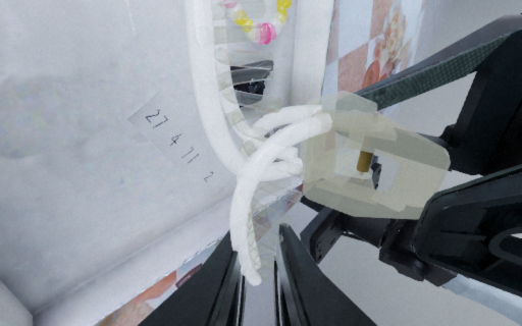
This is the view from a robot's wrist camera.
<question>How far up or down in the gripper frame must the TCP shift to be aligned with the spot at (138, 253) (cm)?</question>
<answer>5.1 centimetres down</answer>
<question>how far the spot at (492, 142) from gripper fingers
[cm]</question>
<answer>11.1 centimetres</answer>
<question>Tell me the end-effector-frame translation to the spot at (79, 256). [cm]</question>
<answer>9.7 centimetres to the left, 3.1 centimetres down, 1.7 centimetres forward</answer>
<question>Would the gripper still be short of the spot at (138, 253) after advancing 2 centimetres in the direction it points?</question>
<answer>Yes</answer>
